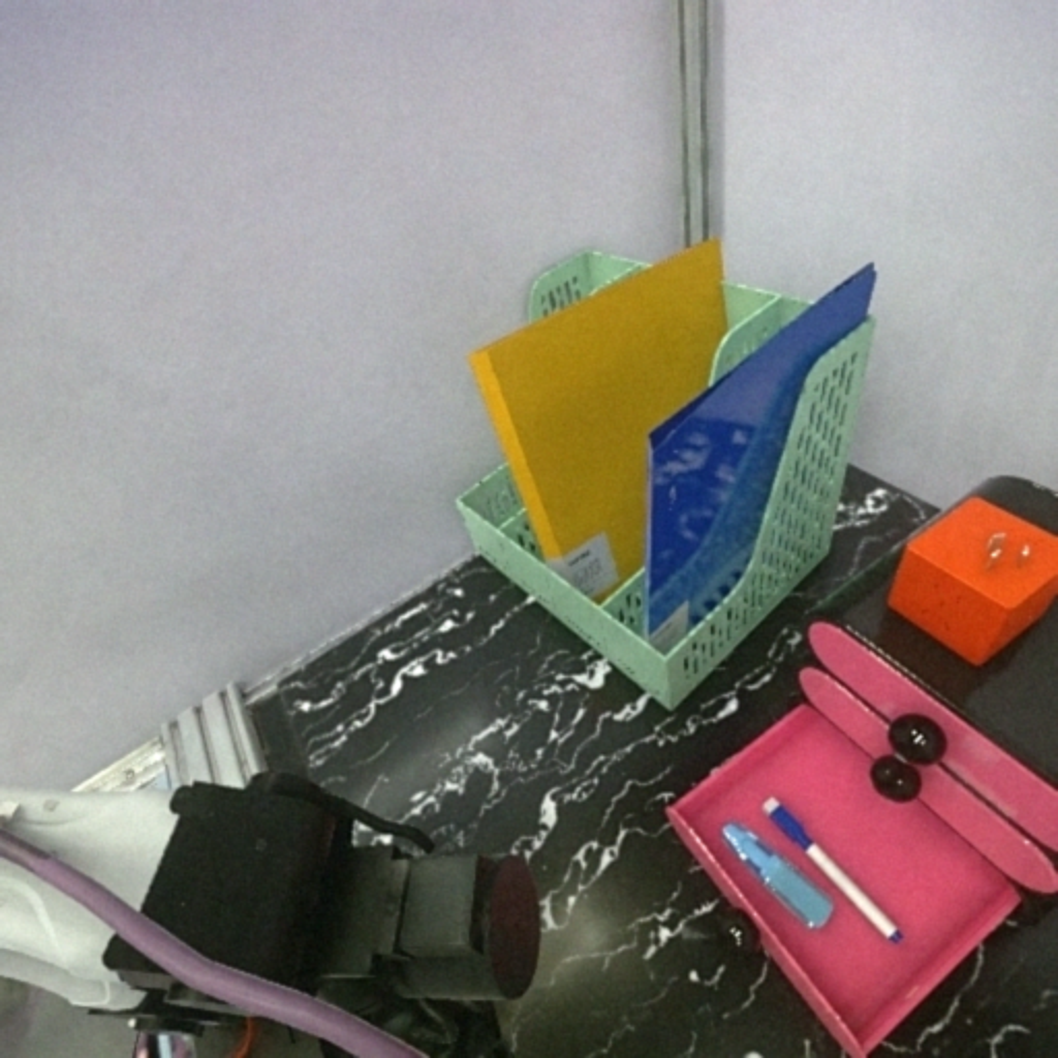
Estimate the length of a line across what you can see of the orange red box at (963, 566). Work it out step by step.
True size ~ 8.6 cm
Edge pixels: (917, 535), (1038, 616)
Size in pixels = sqrt((1038 - 917)**2 + (616 - 535)**2) = 146 px
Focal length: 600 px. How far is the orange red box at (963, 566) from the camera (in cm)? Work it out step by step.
Depth = focal length * true size / size in pixels = 600 * 8.6 / 146 = 35.3 cm
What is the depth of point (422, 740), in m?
0.604
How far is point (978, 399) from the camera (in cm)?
57.3
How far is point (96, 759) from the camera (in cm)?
67.0
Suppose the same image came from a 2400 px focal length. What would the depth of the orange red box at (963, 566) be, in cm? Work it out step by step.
Depth = focal length * true size / size in pixels = 2400 * 8.6 / 146 = 141.4 cm
